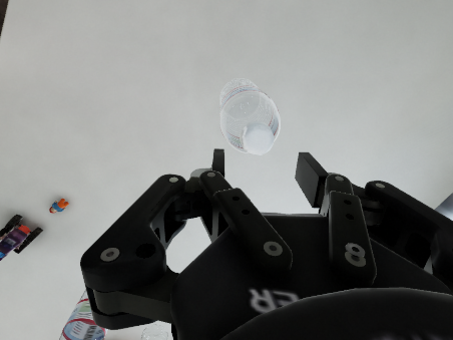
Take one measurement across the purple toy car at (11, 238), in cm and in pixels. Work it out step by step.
True span ≈ 5.3 cm
Opposite edges: (2, 229), (22, 250)
Apparent span = √((22 - 2)² + (250 - 229)²) = 29 px
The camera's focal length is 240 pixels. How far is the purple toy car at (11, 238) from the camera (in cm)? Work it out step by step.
Depth = focal length · true span / apparent span = 240 · 5.3 / 29 = 43.9 cm
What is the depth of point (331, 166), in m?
0.430
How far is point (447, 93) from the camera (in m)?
0.387
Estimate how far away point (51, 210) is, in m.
0.428
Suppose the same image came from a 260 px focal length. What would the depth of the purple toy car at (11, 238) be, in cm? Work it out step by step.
Depth = focal length · true span / apparent span = 260 · 5.3 / 29 = 47.5 cm
